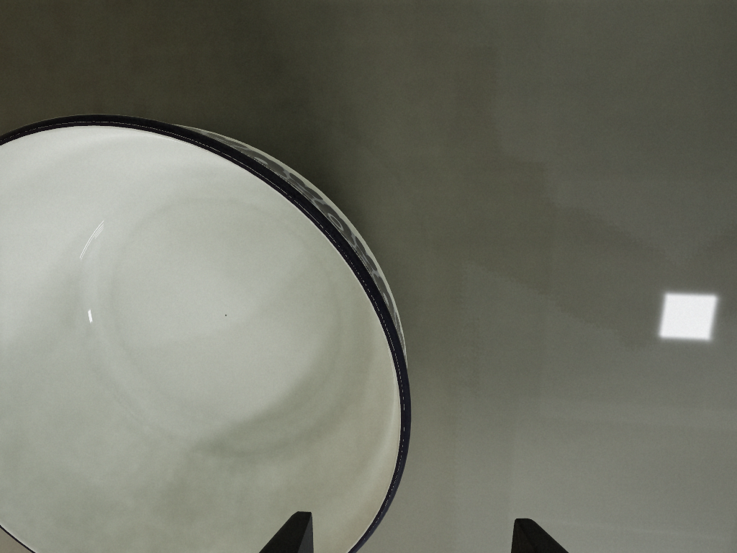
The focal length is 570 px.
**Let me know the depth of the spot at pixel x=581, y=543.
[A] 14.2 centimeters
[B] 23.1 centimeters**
[B]

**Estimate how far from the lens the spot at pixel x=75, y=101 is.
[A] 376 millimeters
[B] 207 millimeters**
[B]

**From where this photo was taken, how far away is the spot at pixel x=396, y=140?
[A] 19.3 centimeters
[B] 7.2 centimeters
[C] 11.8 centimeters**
[A]

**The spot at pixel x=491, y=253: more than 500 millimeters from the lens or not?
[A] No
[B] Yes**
[A]

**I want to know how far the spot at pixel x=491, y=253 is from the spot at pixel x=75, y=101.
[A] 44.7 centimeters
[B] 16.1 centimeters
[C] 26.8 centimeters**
[B]

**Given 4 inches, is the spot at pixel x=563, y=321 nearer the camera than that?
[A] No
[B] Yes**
[A]

